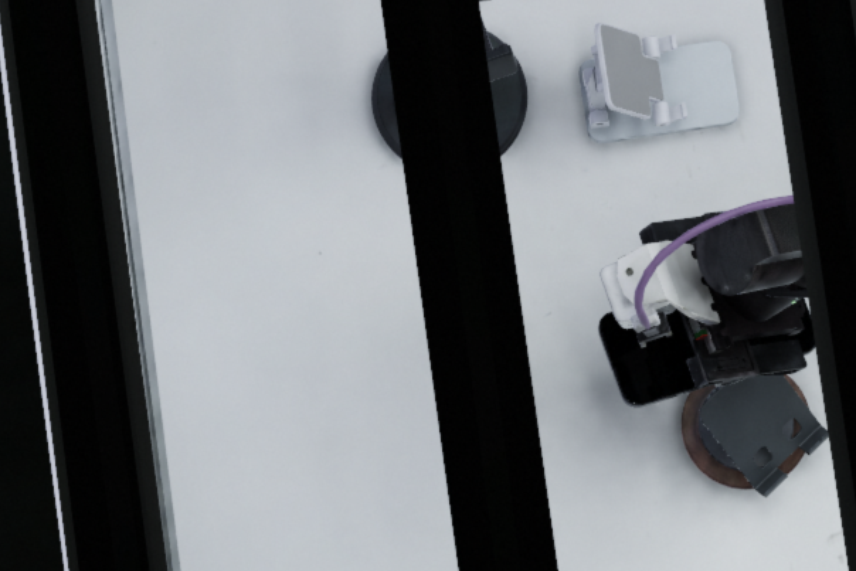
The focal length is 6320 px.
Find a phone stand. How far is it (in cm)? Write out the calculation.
Pixel: (612, 88)
Endpoints: (581, 86), (732, 64)
Apparent size = √((732 − 581)² + (86 − 64)²) = 153 px
Real size ≈ 11.5 cm
Depth = focal length × real size ÷ apparent size = 6320 × 11.5 ÷ 153 = 475.0 cm
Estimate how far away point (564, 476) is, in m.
4.63
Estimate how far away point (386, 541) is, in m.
4.62
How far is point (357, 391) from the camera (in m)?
4.64
